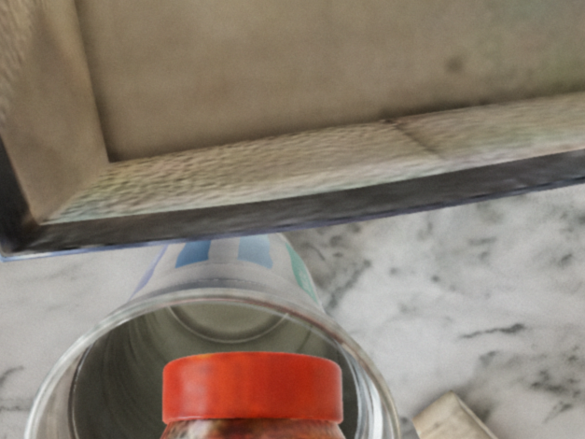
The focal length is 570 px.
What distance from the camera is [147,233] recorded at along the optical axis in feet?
0.45

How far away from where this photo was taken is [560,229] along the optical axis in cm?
26.7

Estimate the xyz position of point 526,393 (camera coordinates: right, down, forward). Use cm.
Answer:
(11.6, 8.6, 29.1)

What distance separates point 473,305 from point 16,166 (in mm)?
211

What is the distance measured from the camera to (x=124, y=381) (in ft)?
0.66

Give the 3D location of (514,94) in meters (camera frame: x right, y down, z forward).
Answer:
(0.093, -0.053, 0.244)

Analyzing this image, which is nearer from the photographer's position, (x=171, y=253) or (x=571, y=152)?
(x=571, y=152)

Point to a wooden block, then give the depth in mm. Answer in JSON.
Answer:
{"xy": [456, 433], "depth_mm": 277}

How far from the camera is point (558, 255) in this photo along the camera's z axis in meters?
0.27

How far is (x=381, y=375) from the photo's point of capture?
141 mm

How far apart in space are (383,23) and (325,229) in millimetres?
91

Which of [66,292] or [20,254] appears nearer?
[20,254]

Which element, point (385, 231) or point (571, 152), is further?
point (385, 231)

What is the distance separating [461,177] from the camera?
0.490ft

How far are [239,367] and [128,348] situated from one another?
0.10m

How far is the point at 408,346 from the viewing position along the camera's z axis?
279 millimetres

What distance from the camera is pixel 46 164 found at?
17.1cm

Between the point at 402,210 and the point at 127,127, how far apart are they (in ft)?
0.48
